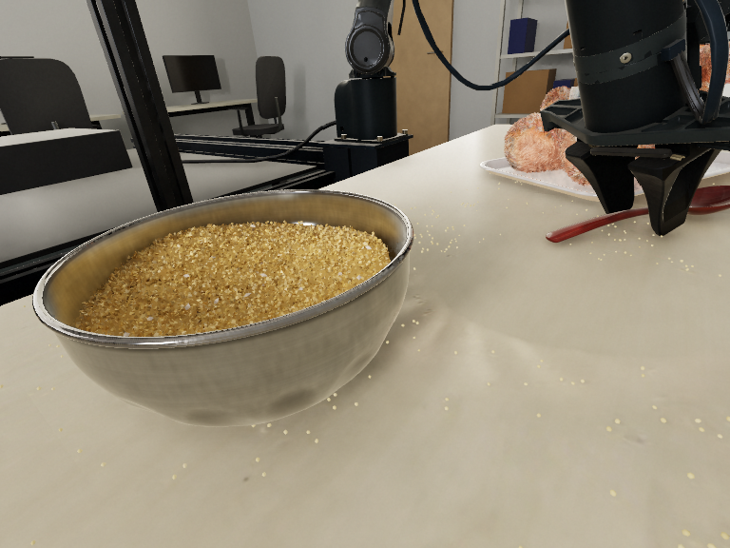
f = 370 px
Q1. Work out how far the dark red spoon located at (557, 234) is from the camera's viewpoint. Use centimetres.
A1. approximately 28.5 centimeters

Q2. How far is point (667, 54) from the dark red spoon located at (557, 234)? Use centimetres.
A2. approximately 12.2 centimeters

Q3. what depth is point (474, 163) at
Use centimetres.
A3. approximately 54.4 centimeters

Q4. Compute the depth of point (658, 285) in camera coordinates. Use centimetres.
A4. approximately 22.2 centimeters

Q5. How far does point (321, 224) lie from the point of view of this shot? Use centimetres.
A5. approximately 21.3 centimeters

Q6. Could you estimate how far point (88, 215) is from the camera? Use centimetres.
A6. approximately 45.4 centimeters

